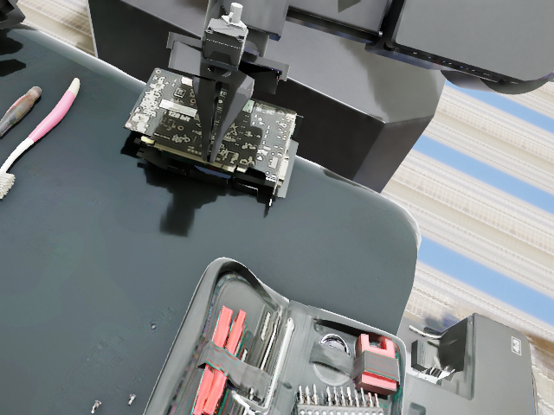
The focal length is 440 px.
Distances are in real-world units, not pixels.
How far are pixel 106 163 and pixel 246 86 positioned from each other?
19.4 centimetres

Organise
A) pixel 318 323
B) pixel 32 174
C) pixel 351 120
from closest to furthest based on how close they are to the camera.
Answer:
pixel 318 323 → pixel 32 174 → pixel 351 120

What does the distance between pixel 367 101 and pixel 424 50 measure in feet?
0.759

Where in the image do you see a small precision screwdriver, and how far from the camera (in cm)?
[17, 109], 46.4 cm

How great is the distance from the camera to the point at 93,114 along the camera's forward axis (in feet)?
1.630

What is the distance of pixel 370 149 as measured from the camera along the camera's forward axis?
0.654 metres

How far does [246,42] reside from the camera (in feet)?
1.185

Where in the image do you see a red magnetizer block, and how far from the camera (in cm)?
(370, 382), 36.8 cm

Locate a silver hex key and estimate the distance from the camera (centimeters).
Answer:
[274,379], 36.5 centimeters

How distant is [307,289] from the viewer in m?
0.433

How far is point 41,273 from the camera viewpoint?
39.1 cm

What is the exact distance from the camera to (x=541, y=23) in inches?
15.43

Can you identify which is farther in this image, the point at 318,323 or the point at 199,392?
the point at 318,323

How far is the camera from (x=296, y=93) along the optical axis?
2.077 ft

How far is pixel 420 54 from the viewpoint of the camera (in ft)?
1.302

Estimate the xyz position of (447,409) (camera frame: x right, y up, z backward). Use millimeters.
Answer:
(217, -258, -560)

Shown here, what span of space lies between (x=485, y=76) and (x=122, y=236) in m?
0.378

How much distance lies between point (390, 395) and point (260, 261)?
0.170 meters

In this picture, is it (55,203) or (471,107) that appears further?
(471,107)

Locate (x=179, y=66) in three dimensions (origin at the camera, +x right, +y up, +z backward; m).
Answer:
(-0.079, 0.116, -0.357)
